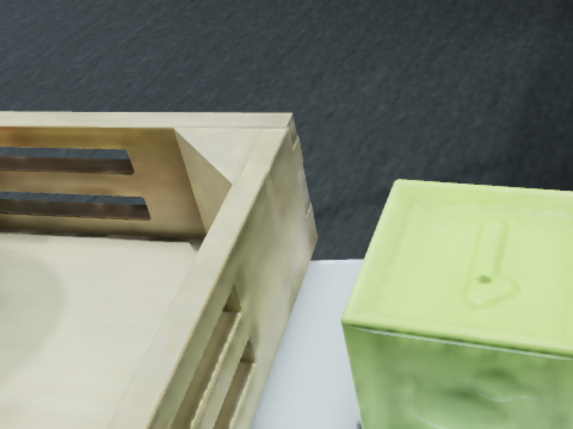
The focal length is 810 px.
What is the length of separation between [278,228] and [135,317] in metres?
0.059

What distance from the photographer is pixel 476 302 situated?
18.1 centimetres

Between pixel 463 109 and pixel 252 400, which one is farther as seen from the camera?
pixel 463 109

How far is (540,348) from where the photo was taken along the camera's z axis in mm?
165

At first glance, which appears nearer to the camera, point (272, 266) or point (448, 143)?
point (272, 266)

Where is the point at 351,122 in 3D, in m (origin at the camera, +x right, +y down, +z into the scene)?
(0.137, -0.195, 1.702)

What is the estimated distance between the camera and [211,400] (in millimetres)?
200

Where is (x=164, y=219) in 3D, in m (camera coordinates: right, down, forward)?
(-0.043, 0.002, 0.288)

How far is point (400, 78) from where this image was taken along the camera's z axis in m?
1.810

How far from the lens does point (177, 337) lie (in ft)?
0.612

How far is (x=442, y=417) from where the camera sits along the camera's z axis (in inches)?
7.64

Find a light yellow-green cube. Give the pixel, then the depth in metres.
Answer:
(481, 334), 0.170 metres

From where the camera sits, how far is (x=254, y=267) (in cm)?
22.5

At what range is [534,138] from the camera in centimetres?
154.8

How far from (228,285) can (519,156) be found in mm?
1387

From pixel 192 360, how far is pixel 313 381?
0.196 feet

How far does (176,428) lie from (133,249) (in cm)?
11.1

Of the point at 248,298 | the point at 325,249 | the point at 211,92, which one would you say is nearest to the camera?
the point at 248,298
